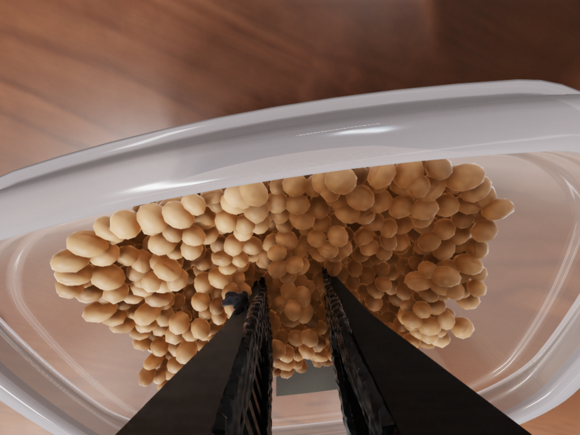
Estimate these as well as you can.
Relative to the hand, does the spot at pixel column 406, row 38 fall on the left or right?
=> Hmm, right.
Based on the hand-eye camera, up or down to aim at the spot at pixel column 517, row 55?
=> Up in the wrist-cam view.
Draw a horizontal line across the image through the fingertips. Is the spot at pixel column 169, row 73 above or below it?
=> The spot at pixel column 169, row 73 appears above the fingertips in the image.
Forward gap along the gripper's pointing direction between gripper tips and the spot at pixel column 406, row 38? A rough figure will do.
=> Approximately 3 cm.
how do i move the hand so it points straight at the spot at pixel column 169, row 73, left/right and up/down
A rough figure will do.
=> Adjust 5 cm to the left and 9 cm up.
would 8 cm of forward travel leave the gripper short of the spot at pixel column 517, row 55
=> no
